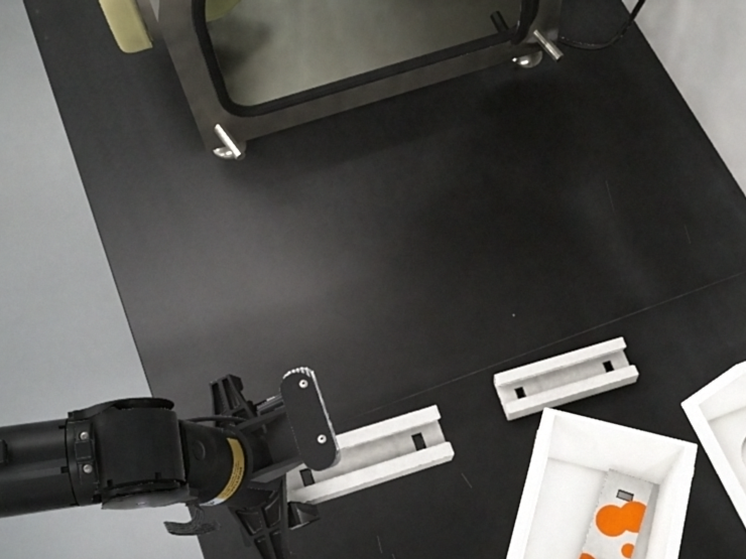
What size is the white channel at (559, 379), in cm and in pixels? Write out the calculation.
Actual span ≈ 15.0 cm
Endpoints: (500, 398), (626, 359)
Span in pixels = sqrt((626 - 500)^2 + (398 - 359)^2) = 132 px
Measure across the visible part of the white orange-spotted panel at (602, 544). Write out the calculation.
Actual span ≈ 4.8 cm
Endpoints: (585, 539), (631, 553)
Span in pixels = sqrt((631 - 585)^2 + (553 - 539)^2) = 48 px
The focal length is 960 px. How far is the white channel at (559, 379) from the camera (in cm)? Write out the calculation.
Depth = focal length * actual span / span in pixels = 960 * 15.0 / 132 = 109.1 cm
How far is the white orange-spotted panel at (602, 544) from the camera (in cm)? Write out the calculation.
Depth = focal length * actual span / span in pixels = 960 * 4.8 / 48 = 96.0 cm
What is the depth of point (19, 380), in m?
1.85
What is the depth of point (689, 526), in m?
1.00
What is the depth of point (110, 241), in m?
1.12
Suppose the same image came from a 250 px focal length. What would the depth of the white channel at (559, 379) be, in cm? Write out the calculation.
Depth = focal length * actual span / span in pixels = 250 * 15.0 / 132 = 28.4 cm
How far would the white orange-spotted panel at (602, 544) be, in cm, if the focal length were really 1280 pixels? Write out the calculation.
Depth = focal length * actual span / span in pixels = 1280 * 4.8 / 48 = 128.0 cm
